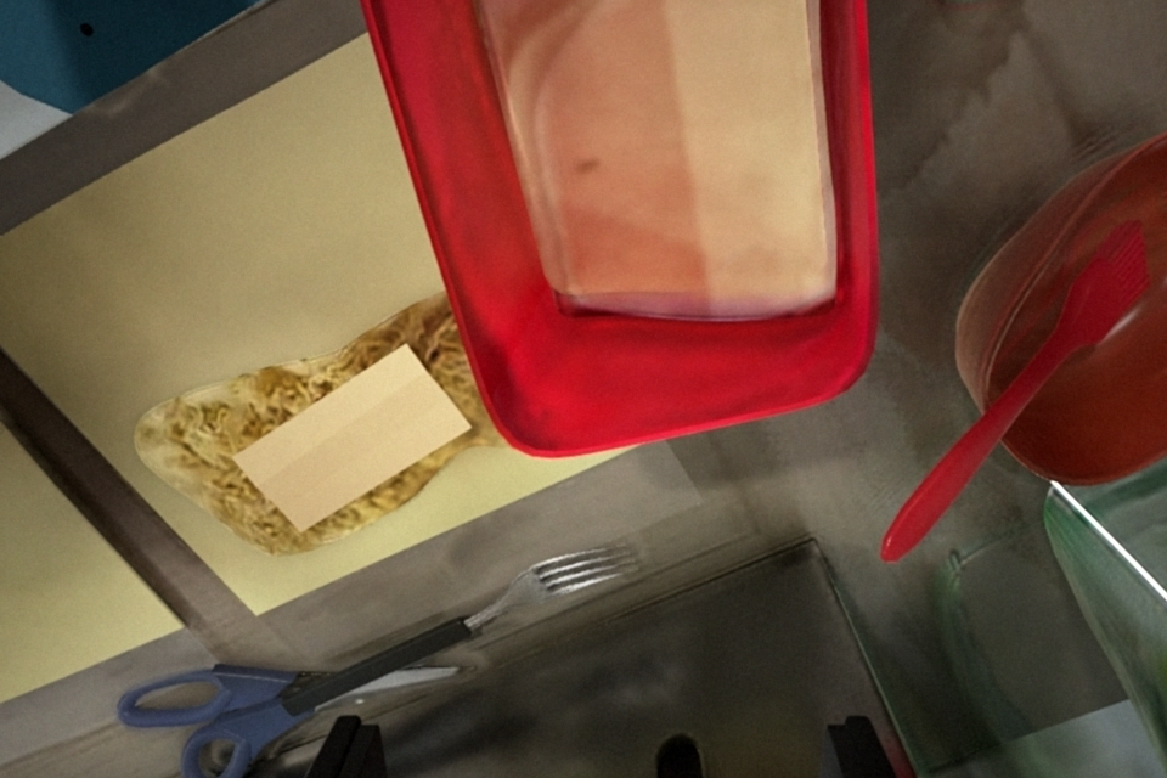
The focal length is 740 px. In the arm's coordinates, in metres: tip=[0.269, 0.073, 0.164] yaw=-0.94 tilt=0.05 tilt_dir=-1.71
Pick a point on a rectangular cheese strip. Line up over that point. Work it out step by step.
Rectangular cheese strip: pixel (317, 469)
Spot straight below the gripper: (599, 450)
Error right in the image ≈ -0.131 m
Error up in the image ≈ -0.067 m
Image right, in the arm's axes = (cos(yaw), sin(yaw)) = (cos(-0.94), sin(-0.94)) = (0.590, -0.808)
Image up, in the arm's axes = (-sin(yaw), cos(yaw)) = (0.808, 0.590)
Move = error right * image right + error up * image up = -0.131 * (0.590, -0.808) + (-0.067) * (0.808, 0.590) = (-0.131, 0.066) m
New position = tip + move = (0.269, 0.073) + (-0.131, 0.066) = (0.138, 0.139) m
Length of the move = sqrt((-0.131)^2 + 0.066^2) = 0.147 m
Lined up before the move (within 0.02 m)? 0.147 >= 0.02, so no
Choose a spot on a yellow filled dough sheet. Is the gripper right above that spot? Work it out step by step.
Yellow filled dough sheet: pixel (257, 195)
Spot straight below the gripper: (599, 450)
Error right in the image ≈ -0.139 m
Error up in the image ≈ 0.056 m
Image right, in the arm's axes = (cos(yaw), sin(yaw)) = (cos(-0.94), sin(-0.94)) = (0.590, -0.808)
Image up, in the arm's axes = (-sin(yaw), cos(yaw)) = (0.808, 0.590)
Move = error right * image right + error up * image up = -0.139 * (0.590, -0.808) + 0.056 * (0.808, 0.590) = (-0.037, 0.145) m
New position = tip + move = (0.269, 0.073) + (-0.037, 0.145) = (0.232, 0.218) m
Length of the move = sqrt((-0.037)^2 + 0.145^2) = 0.150 m
Lined up (within 0.02 m)? 0.150 >= 0.02, so no
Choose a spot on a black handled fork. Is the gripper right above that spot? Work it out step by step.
Black handled fork: pixel (537, 588)
Spot straight below the gripper: (599, 450)
Error right in the image ≈ -0.034 m
Error up in the image ≈ -0.152 m
Image right, in the arm's axes = (cos(yaw), sin(yaw)) = (cos(-0.94), sin(-0.94)) = (0.590, -0.808)
Image up, in the arm's axes = (-sin(yaw), cos(yaw)) = (0.808, 0.590)
Move = error right * image right + error up * image up = -0.034 * (0.590, -0.808) + (-0.152) * (0.808, 0.590) = (-0.143, -0.062) m
New position = tip + move = (0.269, 0.073) + (-0.143, -0.062) = (0.126, 0.011) m
Length of the move = sqrt((-0.143)^2 + (-0.062)^2) = 0.156 m
Lined up (within 0.02 m)? 0.156 >= 0.02, so no
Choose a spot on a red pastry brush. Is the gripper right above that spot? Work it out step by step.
Red pastry brush: pixel (1101, 275)
Spot straight below the gripper: (599, 450)
Error right in the image ≈ 0.209 m
Error up in the image ≈ 0.025 m
Image right, in the arm's axes = (cos(yaw), sin(yaw)) = (cos(-0.94), sin(-0.94)) = (0.590, -0.808)
Image up, in the arm's axes = (-sin(yaw), cos(yaw)) = (0.808, 0.590)
Move = error right * image right + error up * image up = 0.209 * (0.590, -0.808) + 0.025 * (0.808, 0.590) = (0.144, -0.154) m
New position = tip + move = (0.269, 0.073) + (0.144, -0.154) = (0.413, -0.081) m
Length of the move = sqrt(0.144^2 + (-0.154)^2) = 0.211 m
Lined up (within 0.02 m)? 0.211 >= 0.02, so no
